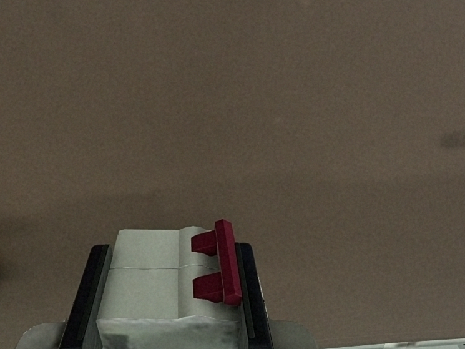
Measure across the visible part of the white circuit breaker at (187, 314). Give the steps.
Real span ≈ 4.3 cm
Edges: (97, 314), (239, 314)
Apparent span = 239 − 97 = 142 px
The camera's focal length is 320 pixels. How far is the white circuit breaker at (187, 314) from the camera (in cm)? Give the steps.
Depth = focal length × real span / apparent span = 320 × 4.3 / 142 = 9.7 cm
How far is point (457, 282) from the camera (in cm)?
22.1
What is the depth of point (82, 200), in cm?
18.1
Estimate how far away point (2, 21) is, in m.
0.127
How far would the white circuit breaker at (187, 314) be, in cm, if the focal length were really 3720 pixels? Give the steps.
Depth = focal length × real span / apparent span = 3720 × 4.3 / 142 = 112.6 cm
